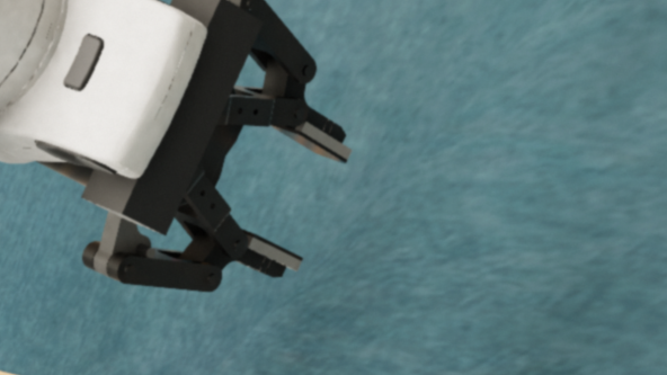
Query: What distance is the spot at pixel <359, 366> from the camera at?
Result: 1.191 meters
Query: Distance from the spot at pixel <497, 3> to the spot at pixel <37, 130>?
Result: 0.449 meters
Query: For this image, determine the depth of the spot at pixel <37, 130>.
Result: 0.831 meters
